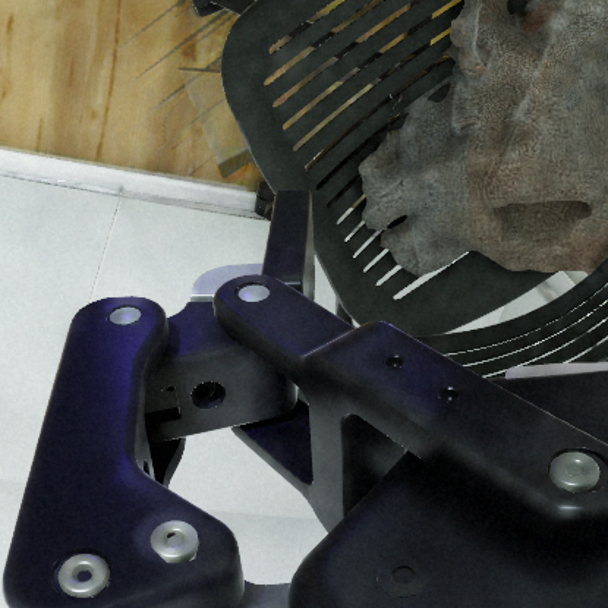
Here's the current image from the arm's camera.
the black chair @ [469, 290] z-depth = 914mm
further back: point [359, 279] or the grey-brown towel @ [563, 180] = point [359, 279]
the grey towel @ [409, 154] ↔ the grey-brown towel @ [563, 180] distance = 172mm
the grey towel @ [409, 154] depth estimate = 817mm
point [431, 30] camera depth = 754mm
